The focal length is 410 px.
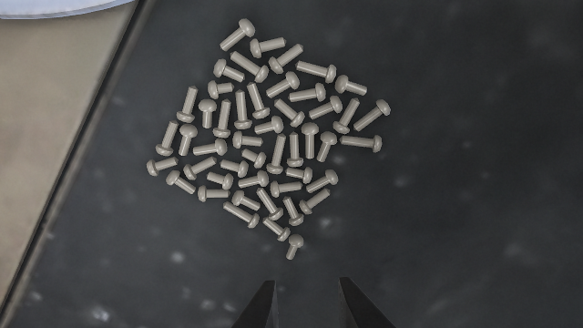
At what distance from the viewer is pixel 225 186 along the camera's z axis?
0.11m

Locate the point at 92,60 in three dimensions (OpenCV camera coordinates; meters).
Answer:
(-0.048, -0.025, 0.099)

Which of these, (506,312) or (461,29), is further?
(506,312)

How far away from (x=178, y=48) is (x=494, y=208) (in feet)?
0.33

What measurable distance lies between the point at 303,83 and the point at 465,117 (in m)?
0.04

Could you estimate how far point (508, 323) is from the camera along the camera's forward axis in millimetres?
140

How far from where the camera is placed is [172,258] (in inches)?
5.04

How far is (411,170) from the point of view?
0.12m

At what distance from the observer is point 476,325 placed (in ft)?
0.46

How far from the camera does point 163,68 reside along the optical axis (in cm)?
10.4

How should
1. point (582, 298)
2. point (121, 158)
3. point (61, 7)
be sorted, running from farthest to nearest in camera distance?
point (582, 298)
point (121, 158)
point (61, 7)

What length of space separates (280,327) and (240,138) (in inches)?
2.82

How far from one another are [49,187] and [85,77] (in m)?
0.03

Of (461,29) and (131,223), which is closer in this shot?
(461,29)

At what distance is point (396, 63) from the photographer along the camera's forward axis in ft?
0.34

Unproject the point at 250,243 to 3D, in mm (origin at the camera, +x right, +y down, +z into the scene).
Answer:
(-13, 25, 126)

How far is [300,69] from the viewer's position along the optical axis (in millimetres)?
102
